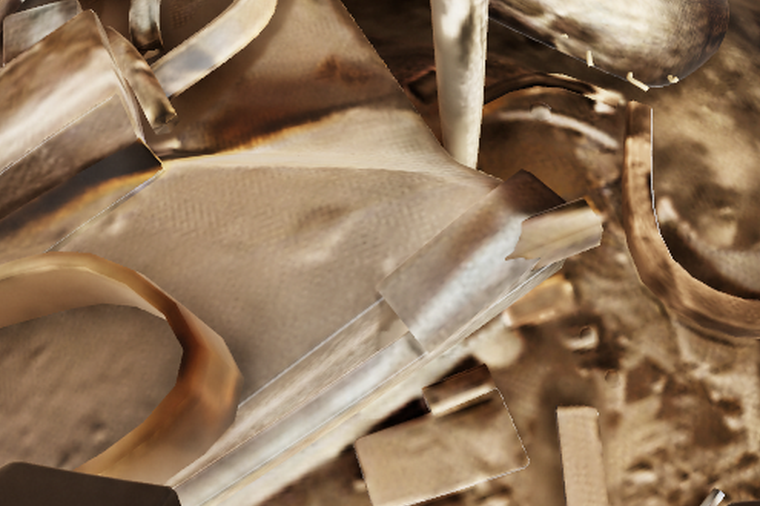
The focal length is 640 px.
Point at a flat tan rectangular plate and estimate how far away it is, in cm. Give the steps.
Location: (410, 471)
Opposite edges: (364, 480), (514, 426)
Size in the image = sqrt((514 - 364)**2 + (480 - 426)**2) = 159 px
Real size ~ 5.1 cm
Depth = focal length * real size / size in the image = 640 * 5.1 / 159 = 20.5 cm
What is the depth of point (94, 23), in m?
0.162
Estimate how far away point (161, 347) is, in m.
0.151
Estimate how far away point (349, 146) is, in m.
0.186
